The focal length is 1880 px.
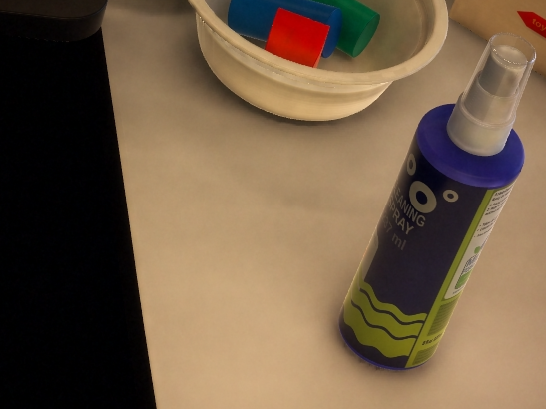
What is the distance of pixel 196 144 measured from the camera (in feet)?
3.305

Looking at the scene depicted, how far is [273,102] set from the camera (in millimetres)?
1017

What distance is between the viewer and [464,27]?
114.1 centimetres

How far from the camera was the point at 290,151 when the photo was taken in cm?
102.2

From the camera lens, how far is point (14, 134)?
2067 mm

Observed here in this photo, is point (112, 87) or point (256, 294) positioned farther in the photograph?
point (112, 87)

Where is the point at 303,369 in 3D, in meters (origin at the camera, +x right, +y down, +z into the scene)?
(0.015, 0.080, 0.913)

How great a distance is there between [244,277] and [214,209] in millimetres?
47

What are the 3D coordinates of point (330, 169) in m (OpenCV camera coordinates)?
(0.031, -0.019, 1.020)

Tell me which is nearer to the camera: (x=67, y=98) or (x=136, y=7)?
(x=136, y=7)

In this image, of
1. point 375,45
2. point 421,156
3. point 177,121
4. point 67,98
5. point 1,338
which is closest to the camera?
point 421,156

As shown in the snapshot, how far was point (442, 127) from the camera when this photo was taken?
84.6 cm

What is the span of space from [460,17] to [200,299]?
0.997 feet

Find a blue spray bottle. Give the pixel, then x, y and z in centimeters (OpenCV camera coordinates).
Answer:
(402, 325), at (6.2, 5.8, 90.1)

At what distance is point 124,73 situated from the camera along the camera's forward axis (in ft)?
3.389

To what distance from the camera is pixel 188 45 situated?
1063 millimetres

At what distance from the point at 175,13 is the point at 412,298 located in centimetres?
27.6

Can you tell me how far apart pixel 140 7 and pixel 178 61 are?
0.047m
